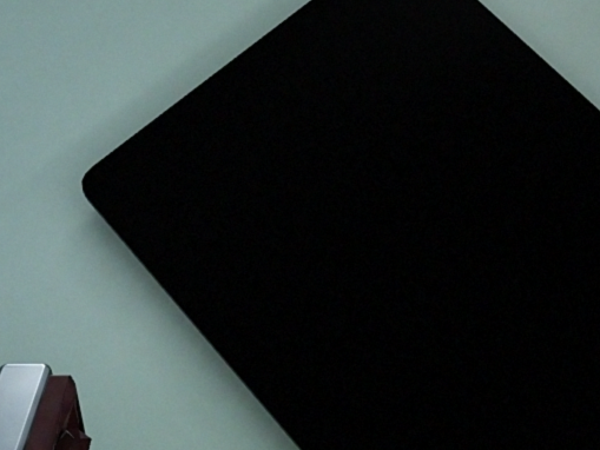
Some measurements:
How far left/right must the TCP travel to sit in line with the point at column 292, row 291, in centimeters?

1.1 cm left

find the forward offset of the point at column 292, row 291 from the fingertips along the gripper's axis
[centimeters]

approx. 9.5 cm

